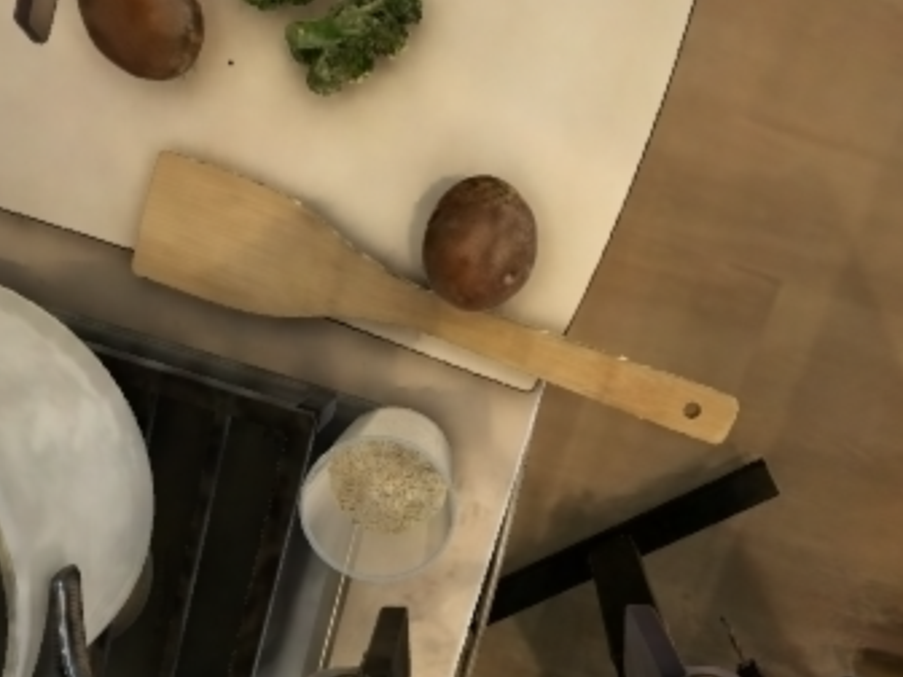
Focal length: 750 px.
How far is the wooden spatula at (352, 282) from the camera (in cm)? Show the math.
Real span ≈ 29.6 cm
Endpoints: (145, 209), (733, 419)
Span in pixels = √((733 − 145)² + (419 − 209)²) = 624 px
Distance = focal length × real span ÷ span in pixels = 750 × 29.6 ÷ 624 = 35.6 cm
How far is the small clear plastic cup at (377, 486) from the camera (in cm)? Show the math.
Real span ≈ 8.3 cm
Endpoints: (377, 408), (377, 582)
Span in pixels = 582 − 408 = 174 px
Distance = focal length × real span ÷ span in pixels = 750 × 8.3 ÷ 174 = 35.8 cm
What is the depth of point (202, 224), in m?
0.349
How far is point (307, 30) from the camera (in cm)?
30.4
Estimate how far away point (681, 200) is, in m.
1.259
